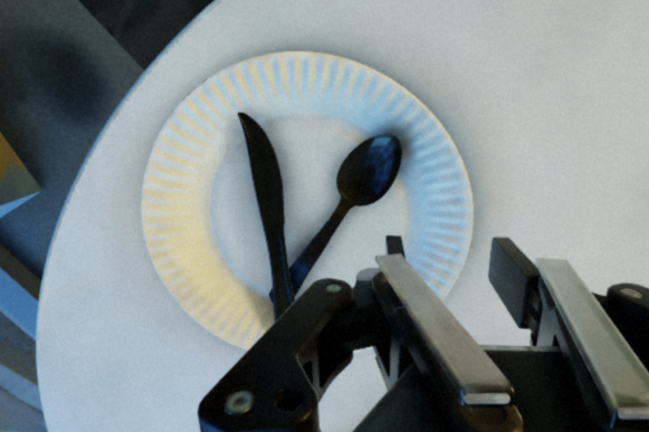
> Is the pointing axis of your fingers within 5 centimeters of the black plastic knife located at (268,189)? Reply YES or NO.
NO.
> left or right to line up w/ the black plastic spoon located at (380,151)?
left
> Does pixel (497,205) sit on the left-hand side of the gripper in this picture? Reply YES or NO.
NO.
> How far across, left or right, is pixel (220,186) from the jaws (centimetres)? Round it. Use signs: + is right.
-14
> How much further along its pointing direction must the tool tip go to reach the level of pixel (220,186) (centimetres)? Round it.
9
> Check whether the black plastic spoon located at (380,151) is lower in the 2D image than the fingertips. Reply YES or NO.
NO.
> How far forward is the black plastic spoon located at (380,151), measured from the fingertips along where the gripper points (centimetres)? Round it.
9
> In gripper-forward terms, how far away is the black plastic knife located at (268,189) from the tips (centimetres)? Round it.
8
